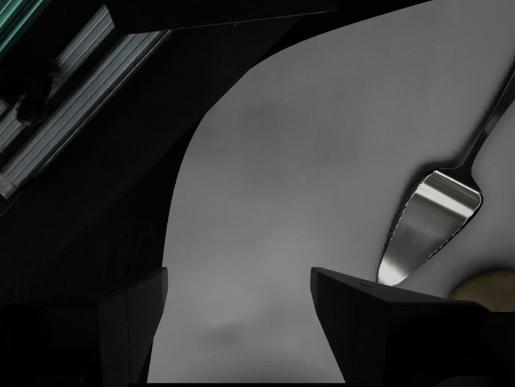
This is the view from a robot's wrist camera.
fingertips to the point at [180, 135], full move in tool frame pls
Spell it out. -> left by forty-one millimetres / up by thirty-six millimetres / forward by one hundred forty-four millimetres
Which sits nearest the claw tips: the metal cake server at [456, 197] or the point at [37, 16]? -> the metal cake server
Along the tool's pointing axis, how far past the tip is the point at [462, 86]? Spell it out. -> one hundred thirty-nine millimetres
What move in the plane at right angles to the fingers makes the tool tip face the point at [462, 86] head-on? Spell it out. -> right by one hundred sixty-one millimetres / up by seventy-two millimetres
